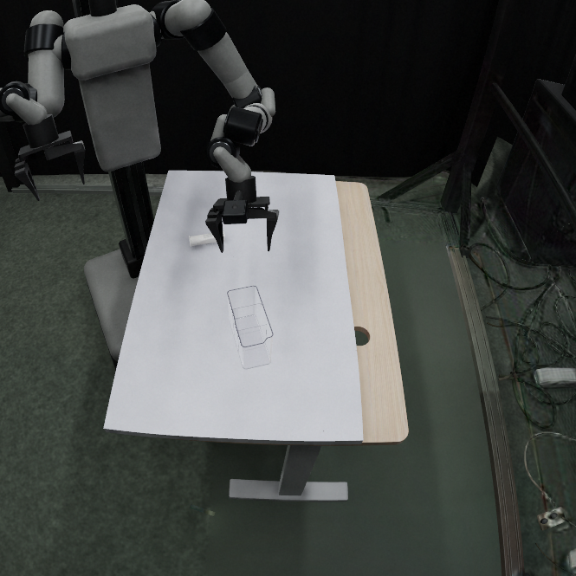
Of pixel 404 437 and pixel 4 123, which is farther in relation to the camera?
pixel 4 123

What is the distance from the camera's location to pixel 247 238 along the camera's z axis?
114.7 cm

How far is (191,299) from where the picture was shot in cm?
101.5

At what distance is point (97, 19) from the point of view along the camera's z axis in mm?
806

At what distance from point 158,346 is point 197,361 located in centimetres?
9.1

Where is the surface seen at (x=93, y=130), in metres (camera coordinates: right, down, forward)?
(-0.467, -0.383, 1.004)

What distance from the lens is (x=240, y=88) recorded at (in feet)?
3.249

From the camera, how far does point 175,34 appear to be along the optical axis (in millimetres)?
905

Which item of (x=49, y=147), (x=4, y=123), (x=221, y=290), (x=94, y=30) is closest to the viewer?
(x=49, y=147)

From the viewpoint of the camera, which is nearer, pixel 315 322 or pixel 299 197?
pixel 315 322

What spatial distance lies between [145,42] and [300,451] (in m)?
0.975

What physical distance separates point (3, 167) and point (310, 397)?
6.870ft

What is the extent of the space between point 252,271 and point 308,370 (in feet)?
0.945

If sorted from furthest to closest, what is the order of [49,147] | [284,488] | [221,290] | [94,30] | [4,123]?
[4,123] > [284,488] > [221,290] > [94,30] > [49,147]

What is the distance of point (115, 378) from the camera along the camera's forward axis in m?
0.873

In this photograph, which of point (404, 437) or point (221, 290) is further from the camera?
point (221, 290)

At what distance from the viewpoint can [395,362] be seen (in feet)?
3.163

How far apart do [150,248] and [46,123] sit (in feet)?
1.532

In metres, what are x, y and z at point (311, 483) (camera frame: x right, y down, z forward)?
(0.077, 0.601, 1.333)

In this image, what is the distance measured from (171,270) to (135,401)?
34.3 cm

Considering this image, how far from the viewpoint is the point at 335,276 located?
1.080m

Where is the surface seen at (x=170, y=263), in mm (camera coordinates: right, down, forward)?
(-282, -58, 1079)

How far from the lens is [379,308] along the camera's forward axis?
1.054 metres
